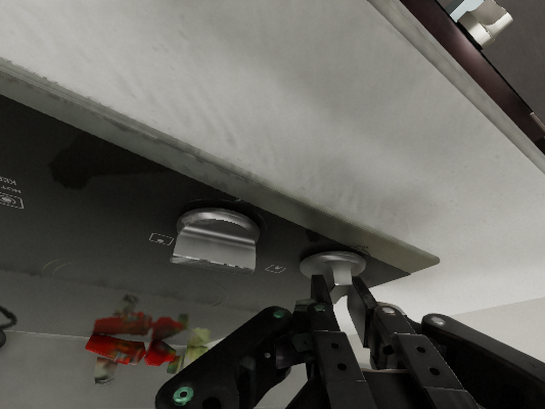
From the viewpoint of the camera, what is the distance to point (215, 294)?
23.4cm

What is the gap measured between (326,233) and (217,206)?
0.197 ft

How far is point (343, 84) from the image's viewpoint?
7.8cm

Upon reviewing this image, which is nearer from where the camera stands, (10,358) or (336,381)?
(336,381)

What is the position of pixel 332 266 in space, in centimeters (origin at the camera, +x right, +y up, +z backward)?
(3.5, -3.5, -14.9)

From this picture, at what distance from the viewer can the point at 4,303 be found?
26.9 centimetres

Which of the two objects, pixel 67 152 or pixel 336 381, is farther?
pixel 67 152

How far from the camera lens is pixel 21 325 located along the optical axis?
362 mm

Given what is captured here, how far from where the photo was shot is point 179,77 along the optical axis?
0.255 ft

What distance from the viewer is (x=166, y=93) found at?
0.269 feet

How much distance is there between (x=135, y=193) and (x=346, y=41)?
10.0cm

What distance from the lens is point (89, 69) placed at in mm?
77

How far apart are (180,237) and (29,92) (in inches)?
2.75

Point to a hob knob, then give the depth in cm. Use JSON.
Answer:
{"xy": [226, 239], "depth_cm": 12.8}

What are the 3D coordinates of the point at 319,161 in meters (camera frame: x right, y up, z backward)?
(0.019, 0.017, -0.103)

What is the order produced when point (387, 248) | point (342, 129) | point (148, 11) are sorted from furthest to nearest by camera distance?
point (387, 248), point (342, 129), point (148, 11)

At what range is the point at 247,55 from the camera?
72mm

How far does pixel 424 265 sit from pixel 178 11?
18.7 cm
